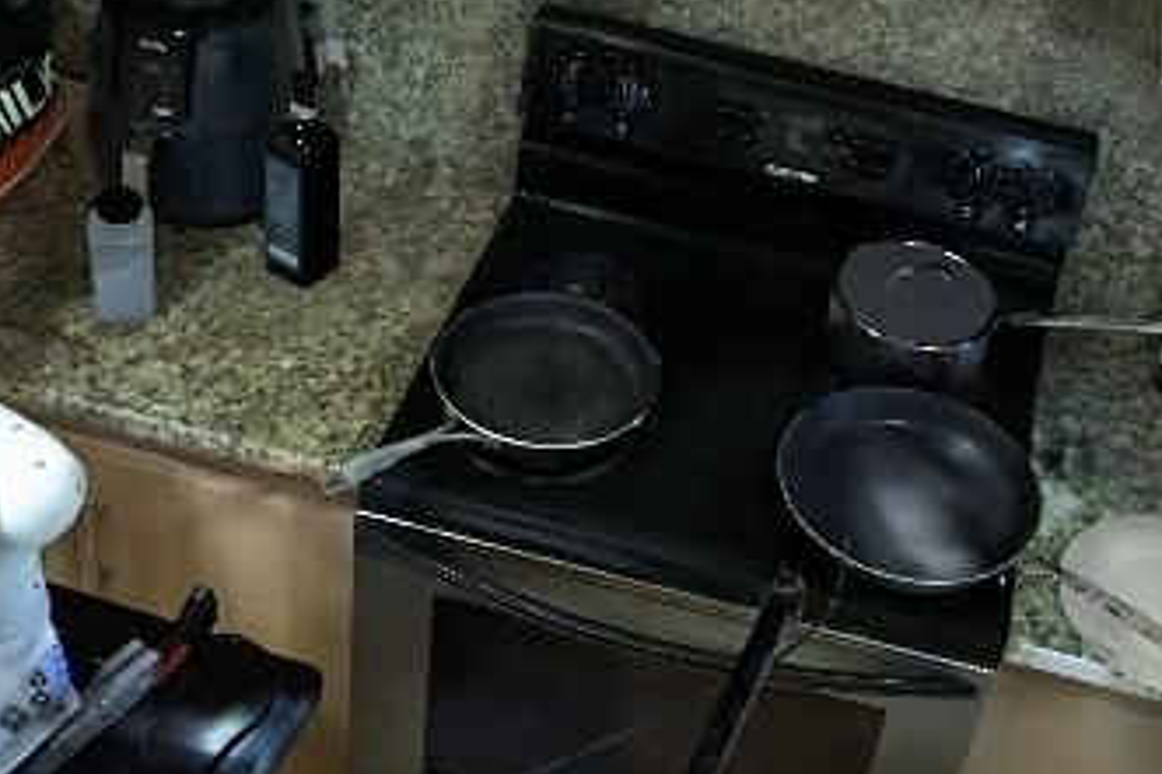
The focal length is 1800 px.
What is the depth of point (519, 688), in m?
2.195
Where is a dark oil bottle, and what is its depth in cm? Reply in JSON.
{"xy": [288, 201], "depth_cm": 229.9}
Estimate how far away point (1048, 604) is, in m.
2.130
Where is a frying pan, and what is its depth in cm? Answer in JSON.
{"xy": [960, 488], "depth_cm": 217.2}
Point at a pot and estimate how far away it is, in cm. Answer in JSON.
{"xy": [841, 337], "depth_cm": 229.2}
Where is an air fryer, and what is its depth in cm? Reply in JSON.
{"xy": [183, 26], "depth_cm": 226.2}
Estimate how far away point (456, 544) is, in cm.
207.2
